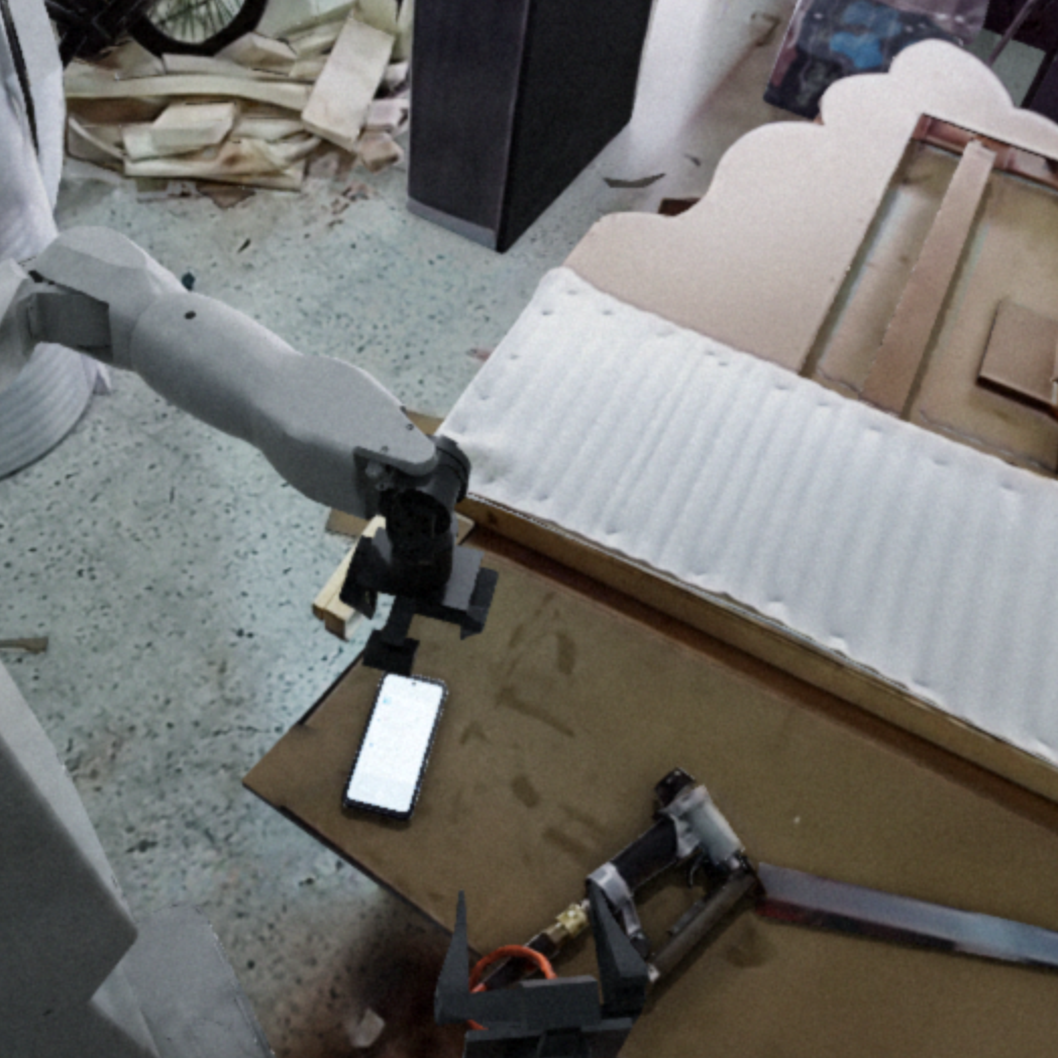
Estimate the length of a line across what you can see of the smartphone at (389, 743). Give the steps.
True size ~ 8.1 cm
Endpoints: (361, 735), (429, 755)
Apparent size = sqrt((429 - 361)**2 + (755 - 735)**2) = 71 px
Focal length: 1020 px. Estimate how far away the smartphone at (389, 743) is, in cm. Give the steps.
Depth = focal length * true size / apparent size = 1020 * 8.1 / 71 = 116.4 cm
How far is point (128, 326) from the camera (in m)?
0.93
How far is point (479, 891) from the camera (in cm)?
108.1
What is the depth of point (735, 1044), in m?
1.01
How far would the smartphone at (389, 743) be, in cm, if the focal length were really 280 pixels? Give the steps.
Depth = focal length * true size / apparent size = 280 * 8.1 / 71 = 31.9 cm
